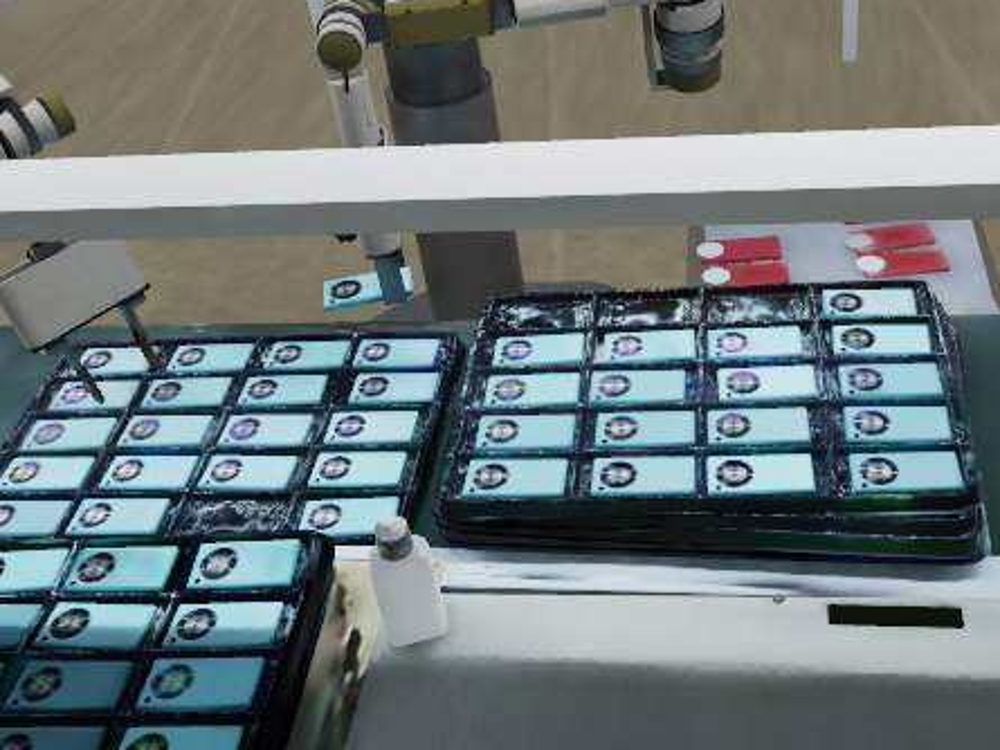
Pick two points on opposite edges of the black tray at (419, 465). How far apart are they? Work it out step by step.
True span ≈ 55.7 cm
Edge pixels: (4, 440), (444, 431)
Span in pixels = √((444 − 4)² + (440 − 431)²) = 440 px
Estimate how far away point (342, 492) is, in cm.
138.8
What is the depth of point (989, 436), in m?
1.37
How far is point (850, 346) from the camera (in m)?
1.40
